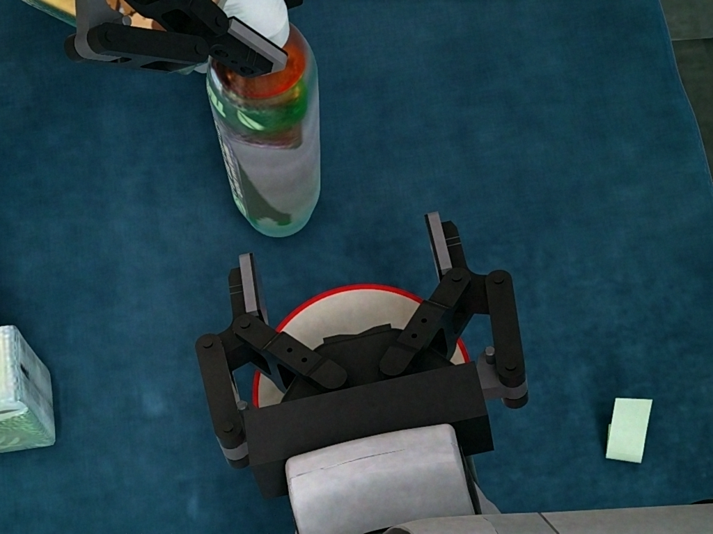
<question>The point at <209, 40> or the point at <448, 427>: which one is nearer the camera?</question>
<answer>The point at <448, 427>.</answer>
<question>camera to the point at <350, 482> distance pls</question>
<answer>Around 0.54 metres.</answer>
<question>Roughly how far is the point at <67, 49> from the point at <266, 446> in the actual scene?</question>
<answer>Around 0.20 metres.</answer>
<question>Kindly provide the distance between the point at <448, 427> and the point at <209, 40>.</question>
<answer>Around 0.22 metres.</answer>
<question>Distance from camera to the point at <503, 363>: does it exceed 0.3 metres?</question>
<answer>Yes.</answer>
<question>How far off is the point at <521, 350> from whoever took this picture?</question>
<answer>Around 0.65 metres.</answer>
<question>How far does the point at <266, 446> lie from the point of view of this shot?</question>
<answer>Around 0.56 metres.</answer>
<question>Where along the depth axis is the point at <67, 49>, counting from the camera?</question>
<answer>Around 0.64 metres.</answer>
